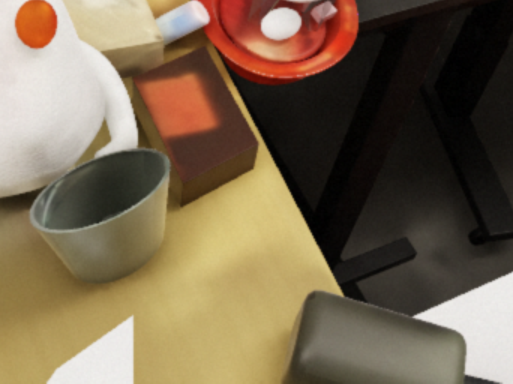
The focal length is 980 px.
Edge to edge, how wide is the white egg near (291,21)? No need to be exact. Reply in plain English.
The breadth of the white egg near (291,21) is about 4 cm.

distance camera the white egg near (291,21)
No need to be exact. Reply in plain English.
Along the camera's viewing axis, the white egg near (291,21) is 95 cm out.

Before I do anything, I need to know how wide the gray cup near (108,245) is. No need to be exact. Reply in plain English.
The gray cup near (108,245) is roughly 10 cm across.

